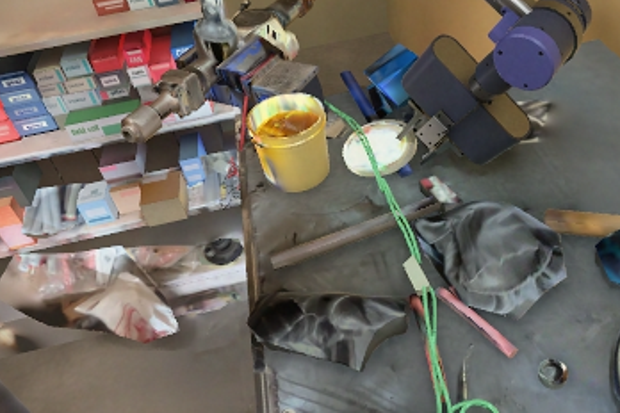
How long do you think the dark grey rag near column 296, row 332 is?
1: 17 cm 2: 36 cm

1

Say the depth of the dark grey rag near column 296, row 332.
1: 65 cm 2: 117 cm

1

With the gripper opened to 9 cm, will the dark grey rag near column 296, row 332 fit between the fingers?
1: No 2: Yes

2

